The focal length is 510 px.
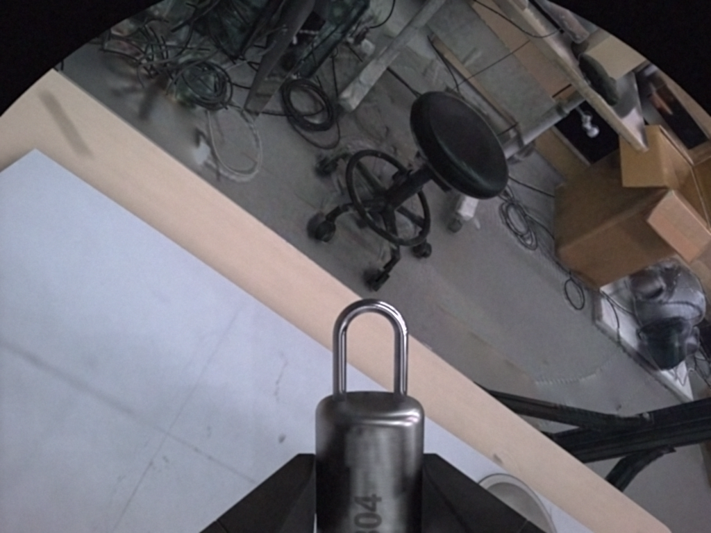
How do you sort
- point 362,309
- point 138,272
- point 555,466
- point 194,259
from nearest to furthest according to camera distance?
point 362,309, point 138,272, point 194,259, point 555,466

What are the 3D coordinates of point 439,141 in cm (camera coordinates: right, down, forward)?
(19.7, -29.4, 120.0)

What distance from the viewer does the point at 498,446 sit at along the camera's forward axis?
57.2 centimetres

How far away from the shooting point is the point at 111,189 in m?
0.422

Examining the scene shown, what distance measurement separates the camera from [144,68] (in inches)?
51.36

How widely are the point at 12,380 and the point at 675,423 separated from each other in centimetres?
149.4

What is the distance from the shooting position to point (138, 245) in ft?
1.293

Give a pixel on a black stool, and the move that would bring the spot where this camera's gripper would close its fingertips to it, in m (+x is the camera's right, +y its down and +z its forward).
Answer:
(450,144), offset (0.229, -0.339, 1.107)

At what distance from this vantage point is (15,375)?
30.9 cm

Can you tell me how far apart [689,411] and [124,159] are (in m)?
1.451

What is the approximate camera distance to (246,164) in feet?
4.569

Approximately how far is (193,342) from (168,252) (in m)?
0.077

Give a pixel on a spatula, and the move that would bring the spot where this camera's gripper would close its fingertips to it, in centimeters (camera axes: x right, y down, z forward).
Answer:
(388, 483), offset (0.6, -0.5, -1.5)

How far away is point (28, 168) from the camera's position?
14.51 inches

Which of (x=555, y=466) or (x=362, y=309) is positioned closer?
(x=362, y=309)

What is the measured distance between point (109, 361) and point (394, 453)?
30.4 cm

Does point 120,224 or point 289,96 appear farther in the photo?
point 289,96

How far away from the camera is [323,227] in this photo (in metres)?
1.411

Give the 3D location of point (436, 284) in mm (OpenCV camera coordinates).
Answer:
(265, 58, 1669)
